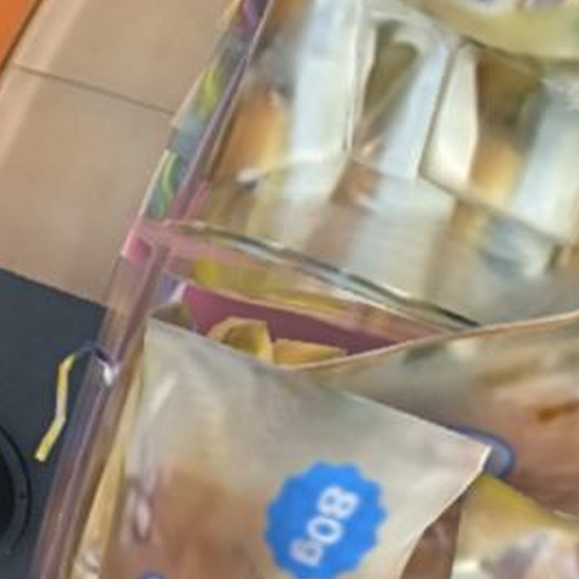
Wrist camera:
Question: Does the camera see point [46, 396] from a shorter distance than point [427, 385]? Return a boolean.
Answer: False

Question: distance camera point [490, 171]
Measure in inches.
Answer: 9.9

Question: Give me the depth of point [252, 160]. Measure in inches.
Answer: 10.1

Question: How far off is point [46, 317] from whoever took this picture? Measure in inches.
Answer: 30.1

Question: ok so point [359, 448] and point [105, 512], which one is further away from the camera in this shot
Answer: point [105, 512]

